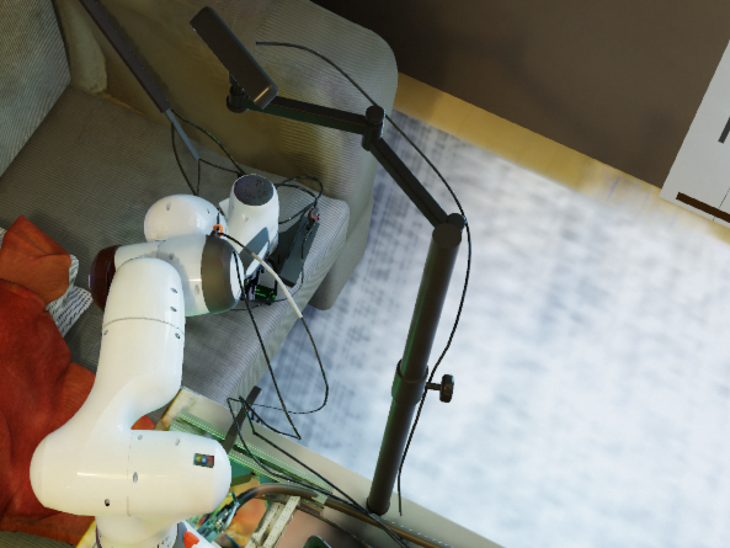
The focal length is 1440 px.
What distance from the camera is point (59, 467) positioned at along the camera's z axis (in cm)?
180.5

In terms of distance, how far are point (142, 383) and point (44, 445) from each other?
145 mm

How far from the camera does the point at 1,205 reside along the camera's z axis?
288.3cm

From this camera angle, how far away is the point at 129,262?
6.395 feet

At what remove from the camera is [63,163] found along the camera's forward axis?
294.6 centimetres

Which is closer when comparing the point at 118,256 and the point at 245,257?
the point at 118,256

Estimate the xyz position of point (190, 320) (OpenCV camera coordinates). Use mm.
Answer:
(-335, 90, 2762)

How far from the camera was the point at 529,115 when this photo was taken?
366.0cm

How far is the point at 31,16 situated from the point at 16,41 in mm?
66

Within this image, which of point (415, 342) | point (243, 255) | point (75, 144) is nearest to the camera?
point (415, 342)

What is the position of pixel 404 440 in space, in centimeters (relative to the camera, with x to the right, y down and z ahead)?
(5.6, 23.5, 204.6)

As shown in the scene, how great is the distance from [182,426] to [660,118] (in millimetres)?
1655

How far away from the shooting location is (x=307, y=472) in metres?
2.255

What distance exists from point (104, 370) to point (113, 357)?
2.1 centimetres

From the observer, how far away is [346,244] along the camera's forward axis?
311.4 centimetres

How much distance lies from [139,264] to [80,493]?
1.059 ft

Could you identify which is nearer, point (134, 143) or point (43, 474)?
point (43, 474)

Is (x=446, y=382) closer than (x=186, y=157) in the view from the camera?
Yes

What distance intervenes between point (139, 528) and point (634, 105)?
196.3 cm

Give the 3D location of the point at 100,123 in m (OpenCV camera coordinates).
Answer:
(-0.555, -0.315, 3.012)

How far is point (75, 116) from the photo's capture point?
3.017 meters

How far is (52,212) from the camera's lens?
9.443ft

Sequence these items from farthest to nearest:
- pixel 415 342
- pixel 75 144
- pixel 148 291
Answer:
pixel 75 144
pixel 148 291
pixel 415 342
